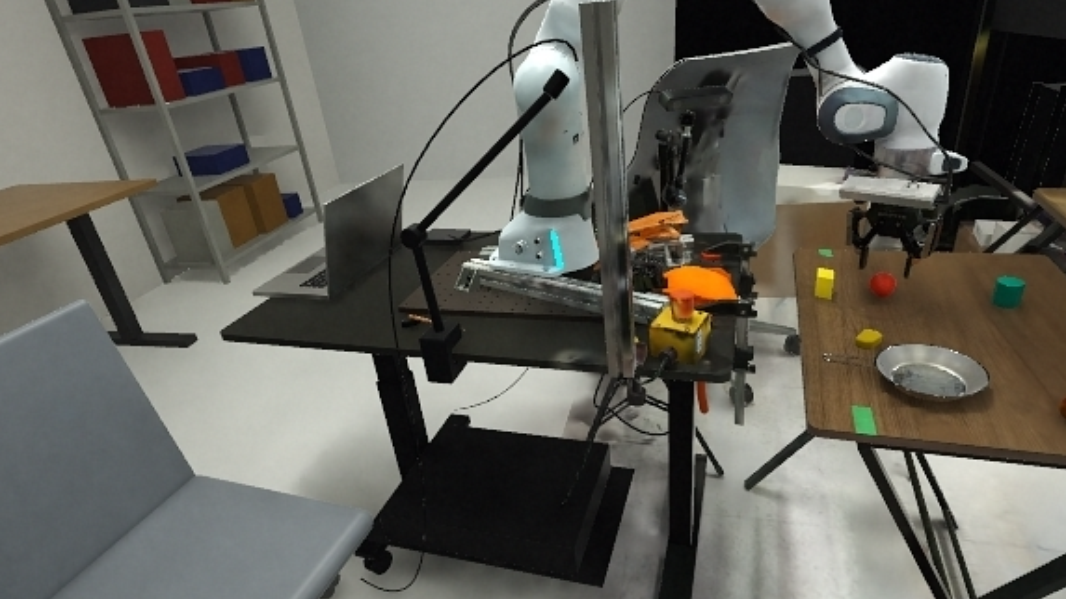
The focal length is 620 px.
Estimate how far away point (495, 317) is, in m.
1.178
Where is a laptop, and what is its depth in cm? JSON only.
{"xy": [369, 218], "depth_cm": 138.9}
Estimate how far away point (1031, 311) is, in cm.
101.2
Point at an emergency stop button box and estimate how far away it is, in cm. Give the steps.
Pixel: (674, 337)
Opposite edges: (679, 290), (679, 362)
Span in the image = 362 − 290 = 72 px
Physical span ≈ 11.4 cm
Depth = focal length × physical span / span in the image = 620 × 11.4 / 72 = 98.2 cm
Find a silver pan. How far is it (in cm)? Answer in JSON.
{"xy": [908, 369], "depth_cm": 90.3}
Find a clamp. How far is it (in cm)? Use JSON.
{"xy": [739, 367], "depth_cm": 108.6}
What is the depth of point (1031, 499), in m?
1.561
